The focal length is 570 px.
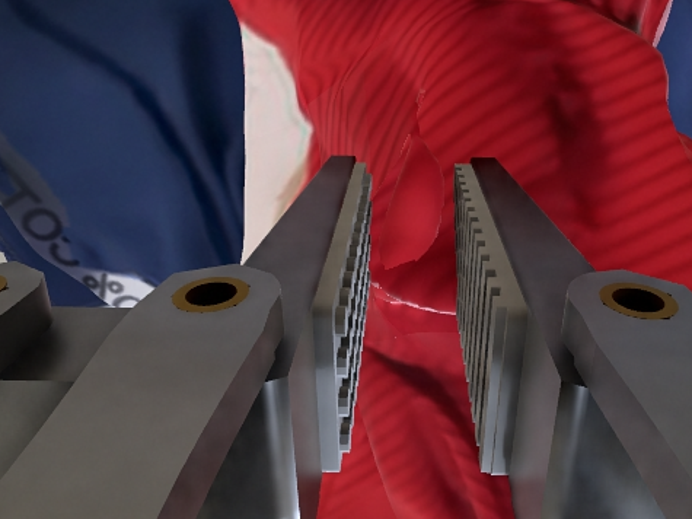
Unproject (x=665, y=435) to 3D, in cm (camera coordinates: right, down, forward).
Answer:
(1.8, 1.0, 3.0)

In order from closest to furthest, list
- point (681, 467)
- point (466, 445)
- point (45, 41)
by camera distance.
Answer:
point (681, 467) → point (466, 445) → point (45, 41)

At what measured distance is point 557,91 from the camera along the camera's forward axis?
11.0cm

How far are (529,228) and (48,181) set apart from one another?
19.8 cm

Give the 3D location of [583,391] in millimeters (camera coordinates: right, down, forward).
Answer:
(18, 10, 42)

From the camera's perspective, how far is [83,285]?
0.240 meters

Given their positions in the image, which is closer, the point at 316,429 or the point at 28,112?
the point at 316,429

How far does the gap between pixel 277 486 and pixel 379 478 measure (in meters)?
0.132

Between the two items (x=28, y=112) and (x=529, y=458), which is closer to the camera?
(x=529, y=458)

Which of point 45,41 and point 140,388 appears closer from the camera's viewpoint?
point 140,388

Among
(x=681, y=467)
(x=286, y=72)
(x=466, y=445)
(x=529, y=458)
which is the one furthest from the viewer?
(x=286, y=72)

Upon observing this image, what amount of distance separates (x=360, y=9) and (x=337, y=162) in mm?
72

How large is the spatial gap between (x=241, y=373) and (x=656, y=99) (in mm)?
108

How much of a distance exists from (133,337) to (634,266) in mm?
93

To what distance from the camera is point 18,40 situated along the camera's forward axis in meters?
0.204

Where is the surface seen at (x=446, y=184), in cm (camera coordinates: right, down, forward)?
(1.9, -1.4, 10.4)

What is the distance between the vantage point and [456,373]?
0.441 feet

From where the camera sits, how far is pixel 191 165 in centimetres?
21.4

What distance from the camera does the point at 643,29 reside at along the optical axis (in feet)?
0.429

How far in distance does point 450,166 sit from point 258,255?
5.2 cm

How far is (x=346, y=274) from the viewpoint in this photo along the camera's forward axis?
0.065 m

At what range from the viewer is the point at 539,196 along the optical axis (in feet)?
0.333

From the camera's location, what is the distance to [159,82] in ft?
0.675
